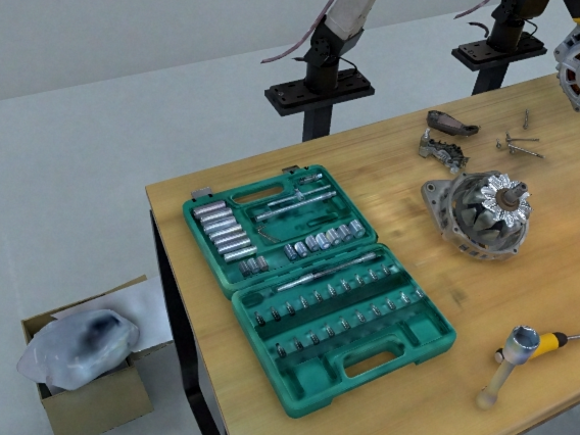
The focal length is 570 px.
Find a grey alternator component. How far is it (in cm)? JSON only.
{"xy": [485, 231], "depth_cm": 84.6}
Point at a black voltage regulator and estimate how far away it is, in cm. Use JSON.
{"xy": [449, 124], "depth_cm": 108.3}
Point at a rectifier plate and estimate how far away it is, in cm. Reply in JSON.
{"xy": [451, 160], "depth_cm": 101.9}
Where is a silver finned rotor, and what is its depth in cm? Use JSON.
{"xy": [490, 202], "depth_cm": 82.2}
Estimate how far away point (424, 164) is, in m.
1.033
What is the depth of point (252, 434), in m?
0.679
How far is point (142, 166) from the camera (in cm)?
212.1
